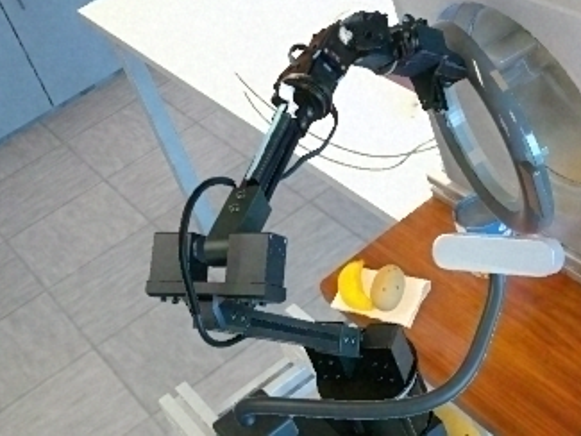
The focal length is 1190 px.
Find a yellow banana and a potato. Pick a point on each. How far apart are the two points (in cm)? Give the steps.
Yellow banana: pixel (349, 293), depth ≈ 140.7 cm
Potato: pixel (385, 299), depth ≈ 137.7 cm
Offset across the image ≈ 4.2 cm
Depth offset = 140.7 − 137.7 = 3.0 cm
Total distance = √(offset across the image² + depth offset²) = √(4.2² + 3.0²) = 5.2 cm
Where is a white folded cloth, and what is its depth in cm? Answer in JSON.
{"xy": [415, 286], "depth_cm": 141.1}
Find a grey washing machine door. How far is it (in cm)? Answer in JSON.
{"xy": [494, 156], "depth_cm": 128.8}
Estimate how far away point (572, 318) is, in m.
1.309
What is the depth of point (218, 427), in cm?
85.3
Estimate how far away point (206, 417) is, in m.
1.291
